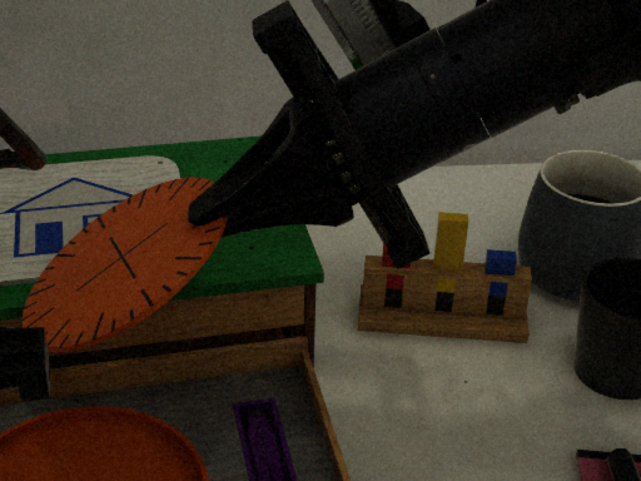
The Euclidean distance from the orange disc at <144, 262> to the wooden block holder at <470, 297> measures 11.4 inches.
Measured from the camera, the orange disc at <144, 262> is 19.0 inches away.
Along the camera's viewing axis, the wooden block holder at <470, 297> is 27.5 inches out.
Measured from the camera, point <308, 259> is 23.0 inches away.
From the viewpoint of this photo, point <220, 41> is 33.0 inches away.
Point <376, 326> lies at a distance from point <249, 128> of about 10.4 inches.
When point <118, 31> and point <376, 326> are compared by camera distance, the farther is point <118, 31>.
